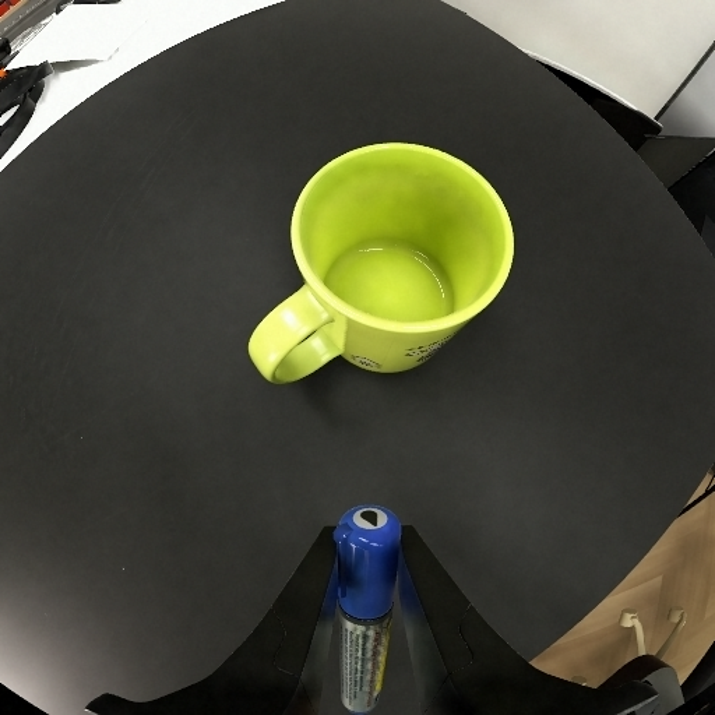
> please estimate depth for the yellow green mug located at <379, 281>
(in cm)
Somewhere near 21.6 centimeters.
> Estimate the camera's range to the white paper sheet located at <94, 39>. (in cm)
Roughly 32.6 centimeters from the viewpoint.
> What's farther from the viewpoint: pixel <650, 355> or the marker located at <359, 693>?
Pixel <650, 355> lies farther out.
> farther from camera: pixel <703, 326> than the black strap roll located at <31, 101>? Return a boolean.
false
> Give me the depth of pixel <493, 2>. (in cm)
The depth is 70.4 centimeters.
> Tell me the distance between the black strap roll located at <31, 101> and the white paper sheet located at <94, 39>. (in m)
Approximately 0.145 meters.
